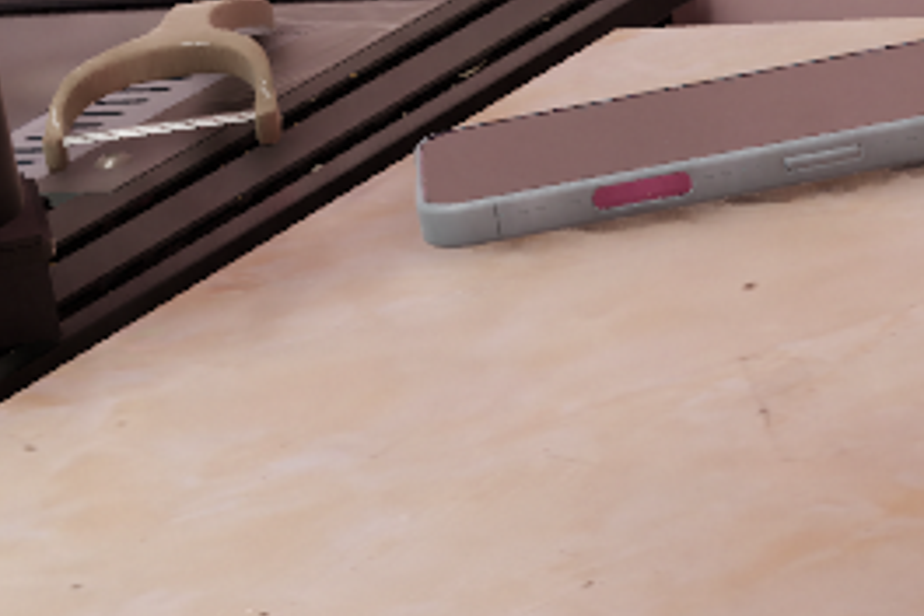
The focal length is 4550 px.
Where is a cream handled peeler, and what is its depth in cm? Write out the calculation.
Location: (190, 50)
Endpoints: (56, 97), (269, 69)
Size in the image = √((269 − 56)² + (97 − 69)²) = 215 px
Physical size ≈ 5.6 cm
Distance = focal length × physical size ÷ size in the image = 4550 × 5.6 ÷ 215 = 118.5 cm
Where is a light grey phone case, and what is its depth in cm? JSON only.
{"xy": [715, 180], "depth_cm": 101.7}
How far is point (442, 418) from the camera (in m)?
0.90
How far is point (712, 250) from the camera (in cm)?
98.7
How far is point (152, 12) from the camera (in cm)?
132.7
